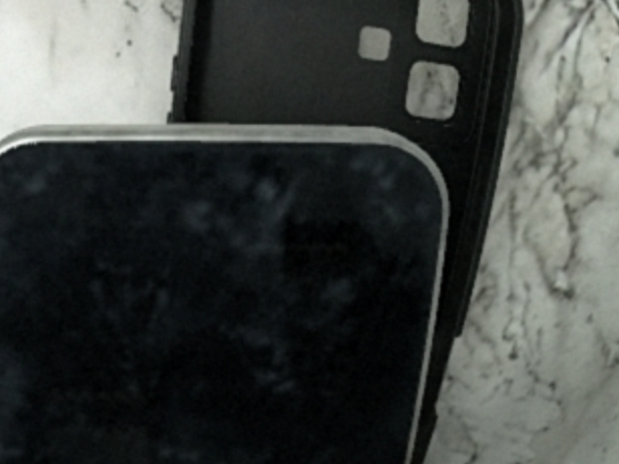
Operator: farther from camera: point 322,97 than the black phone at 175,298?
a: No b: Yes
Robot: b
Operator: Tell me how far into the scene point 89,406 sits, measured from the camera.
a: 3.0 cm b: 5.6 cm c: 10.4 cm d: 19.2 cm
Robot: c
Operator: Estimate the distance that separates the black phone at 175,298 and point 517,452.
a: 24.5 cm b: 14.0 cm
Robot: b
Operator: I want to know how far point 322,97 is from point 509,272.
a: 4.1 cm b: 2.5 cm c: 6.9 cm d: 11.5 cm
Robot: c
